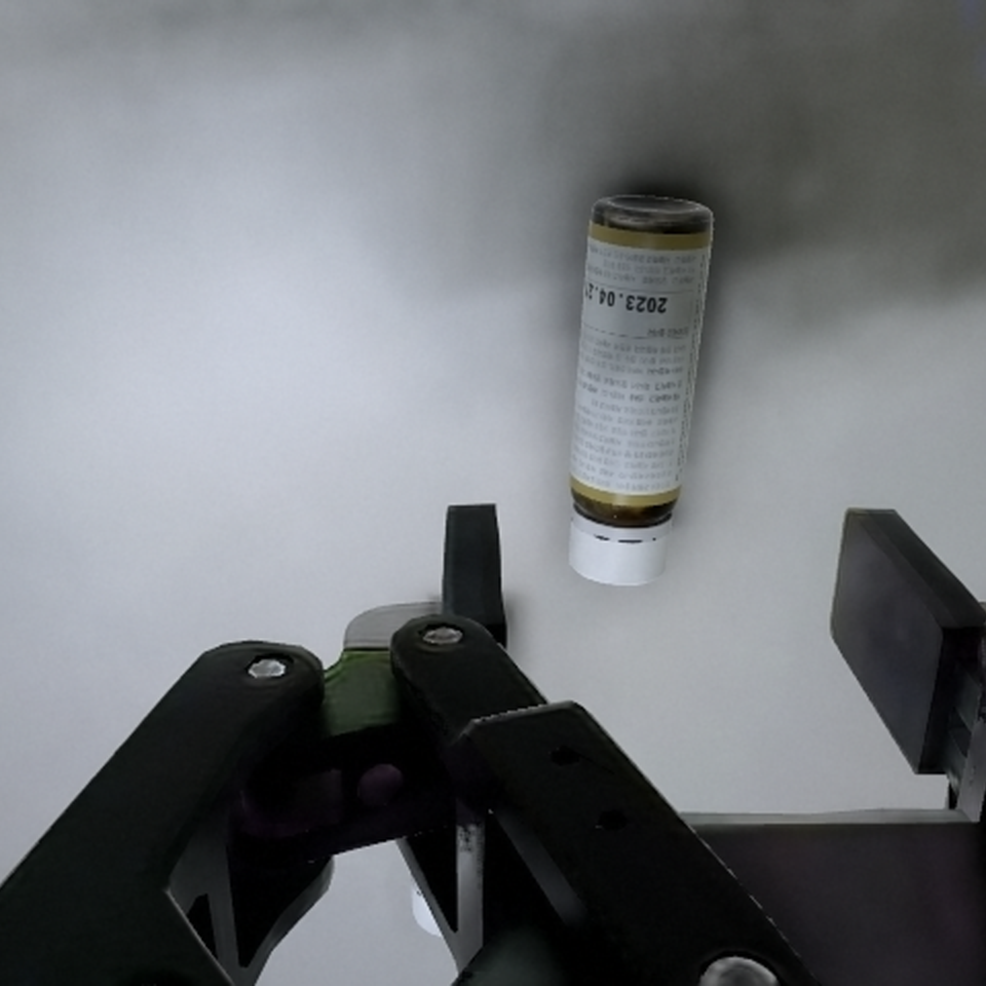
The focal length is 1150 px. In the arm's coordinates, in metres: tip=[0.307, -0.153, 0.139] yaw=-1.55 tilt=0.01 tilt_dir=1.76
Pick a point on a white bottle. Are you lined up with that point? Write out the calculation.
White bottle: at (643, 368)
Going straight down, the gripper lands at: (616, 428)
Error right in the picture: about 0.004 m
Error up in the picture: about 0.013 m
Picture right, in the arm's axes = (cos(yaw), sin(yaw)) = (cos(-1.55), sin(-1.55)) = (0.021, -1.000)
Picture up, in the arm's axes = (-sin(yaw), cos(yaw)) = (1.000, 0.021)
Move = error right * picture right + error up * picture up = 0.004 * (0.021, -1.000) + 0.013 * (1.000, 0.021) = (0.013, -0.004) m
Target = tip + move = (0.307, -0.153) + (0.013, -0.004) = (0.320, -0.157) m
Distance to move = sqrt(0.013^2 + (-0.004)^2) = 0.014 m
Lined up (within 0.02 m)? 0.014 < 0.02, so yes
